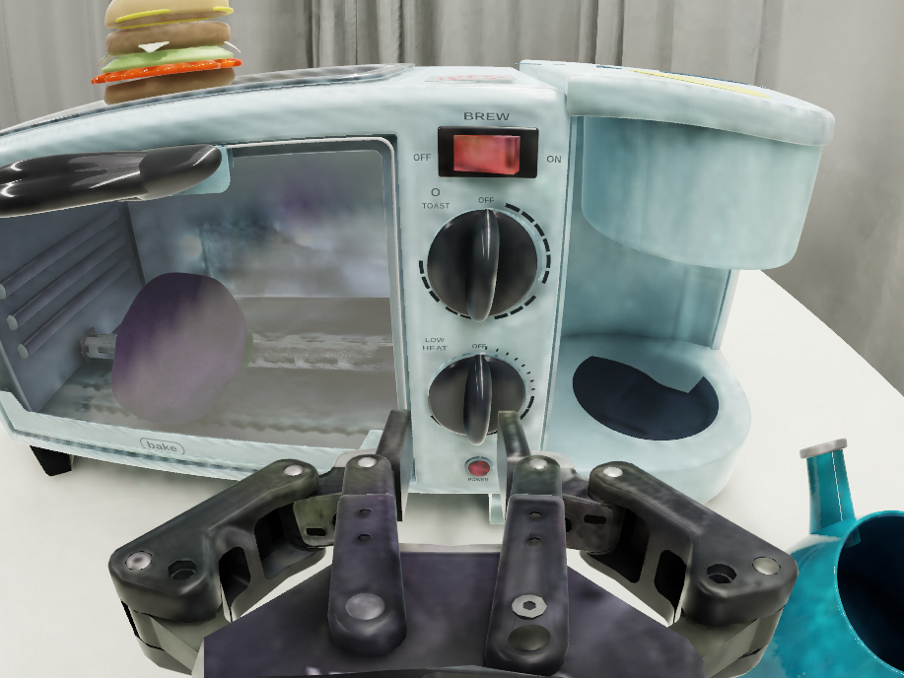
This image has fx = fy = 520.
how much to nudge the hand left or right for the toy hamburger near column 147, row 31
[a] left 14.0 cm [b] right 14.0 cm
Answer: [a] left 14.0 cm
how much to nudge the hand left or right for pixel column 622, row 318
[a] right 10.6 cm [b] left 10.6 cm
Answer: [a] right 10.6 cm
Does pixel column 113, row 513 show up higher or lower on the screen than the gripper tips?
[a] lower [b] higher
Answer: [a] lower
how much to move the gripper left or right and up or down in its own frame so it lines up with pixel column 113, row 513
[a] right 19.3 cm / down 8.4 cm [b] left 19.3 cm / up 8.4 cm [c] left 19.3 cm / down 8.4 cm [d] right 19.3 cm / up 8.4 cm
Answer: [c] left 19.3 cm / down 8.4 cm
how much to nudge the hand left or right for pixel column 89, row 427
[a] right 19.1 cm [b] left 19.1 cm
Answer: [b] left 19.1 cm
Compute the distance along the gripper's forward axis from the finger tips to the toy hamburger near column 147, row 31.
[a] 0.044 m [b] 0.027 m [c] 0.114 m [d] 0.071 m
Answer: [a] 0.044 m
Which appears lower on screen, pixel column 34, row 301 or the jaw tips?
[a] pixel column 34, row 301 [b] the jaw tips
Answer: [b] the jaw tips
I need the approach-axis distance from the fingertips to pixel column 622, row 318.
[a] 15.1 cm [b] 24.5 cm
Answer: [a] 15.1 cm
